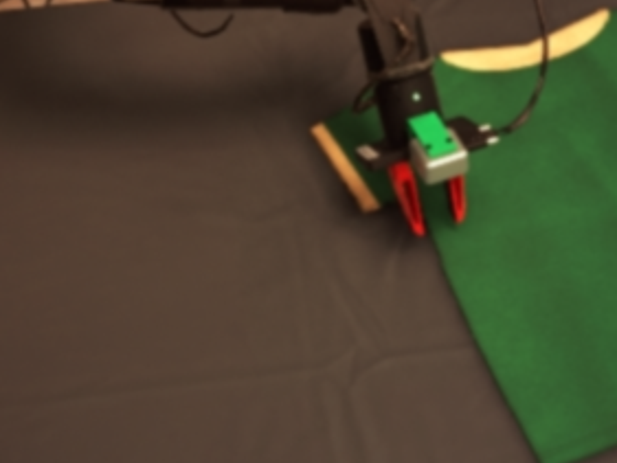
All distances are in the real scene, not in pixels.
> Any idea how far the point at (319, 396) is from the point at (91, 84)?
1.3 ft
> please estimate depth for the point at (585, 205)
7.7 ft
> Need depth of the point at (319, 396) from the camera.
7.3 ft
> Looking at this photo, what's the depth of the point at (91, 84)?
7.9 ft
